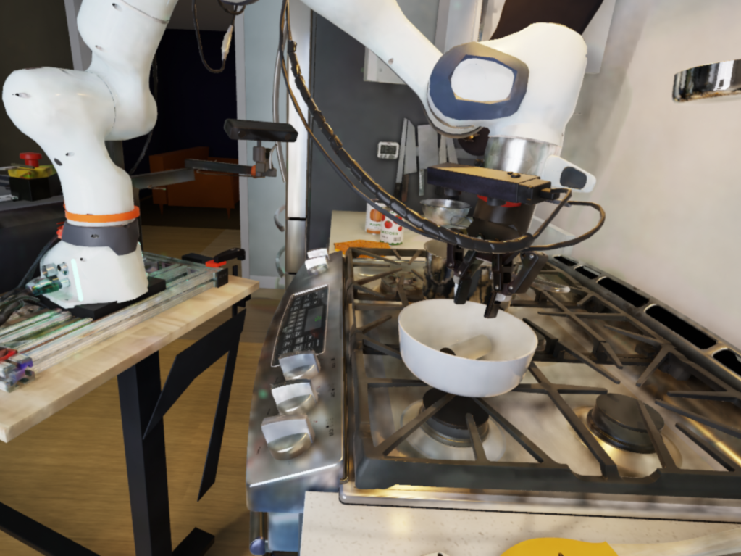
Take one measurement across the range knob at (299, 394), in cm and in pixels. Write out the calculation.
Real size ~ 5.4 cm
Opposite edges: (275, 402), (315, 390)
Apparent size = sqrt((315 - 275)**2 + (402 - 390)**2) = 42 px
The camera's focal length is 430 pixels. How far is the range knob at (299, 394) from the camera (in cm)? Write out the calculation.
Distance from the camera = focal length * real size / apparent size = 430 * 5.4 / 42 = 55.3 cm
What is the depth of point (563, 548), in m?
0.378
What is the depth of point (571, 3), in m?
0.892
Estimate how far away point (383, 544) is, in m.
0.389
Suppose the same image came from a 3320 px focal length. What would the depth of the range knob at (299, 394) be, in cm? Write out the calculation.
Distance from the camera = focal length * real size / apparent size = 3320 * 5.4 / 42 = 426.9 cm
